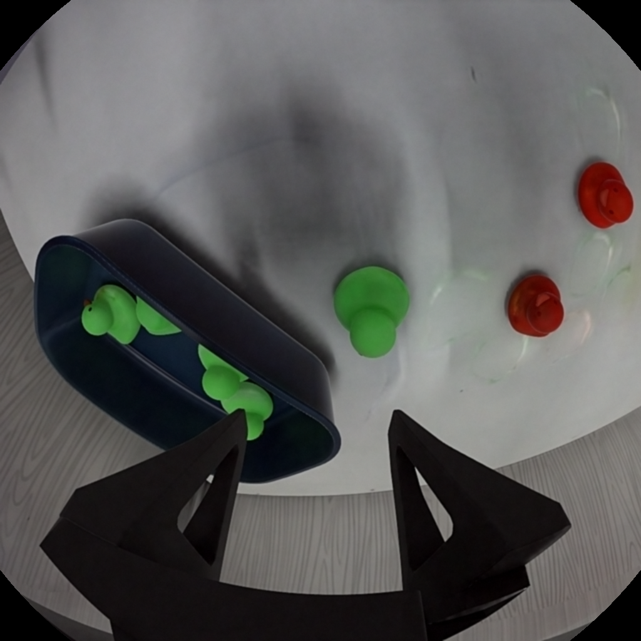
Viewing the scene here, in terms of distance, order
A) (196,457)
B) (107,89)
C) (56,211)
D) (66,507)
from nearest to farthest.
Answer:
(66,507) < (196,457) < (107,89) < (56,211)

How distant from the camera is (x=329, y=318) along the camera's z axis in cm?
19.8

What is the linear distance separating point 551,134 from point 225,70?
0.198 metres

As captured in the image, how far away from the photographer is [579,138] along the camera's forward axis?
0.324ft

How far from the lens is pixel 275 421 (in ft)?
0.861

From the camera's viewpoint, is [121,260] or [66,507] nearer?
[66,507]

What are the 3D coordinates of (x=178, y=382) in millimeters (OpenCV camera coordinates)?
(-142, 62, 250)

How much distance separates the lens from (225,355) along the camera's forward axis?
0.431 ft

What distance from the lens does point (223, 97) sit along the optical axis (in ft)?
0.375

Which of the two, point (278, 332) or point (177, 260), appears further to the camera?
point (278, 332)

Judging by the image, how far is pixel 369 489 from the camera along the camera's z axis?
1.276 feet

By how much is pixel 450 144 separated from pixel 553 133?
3.10 inches

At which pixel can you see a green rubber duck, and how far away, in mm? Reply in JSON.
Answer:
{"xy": [368, 308], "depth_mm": 163}

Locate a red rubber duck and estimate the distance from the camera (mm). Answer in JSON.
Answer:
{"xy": [594, 195], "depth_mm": 104}

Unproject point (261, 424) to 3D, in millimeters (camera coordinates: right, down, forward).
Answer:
(-51, 90, 227)

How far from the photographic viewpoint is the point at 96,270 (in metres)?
0.175

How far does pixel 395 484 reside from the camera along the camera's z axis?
90mm

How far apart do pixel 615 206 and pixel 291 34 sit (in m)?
0.209

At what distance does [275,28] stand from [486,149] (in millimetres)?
136
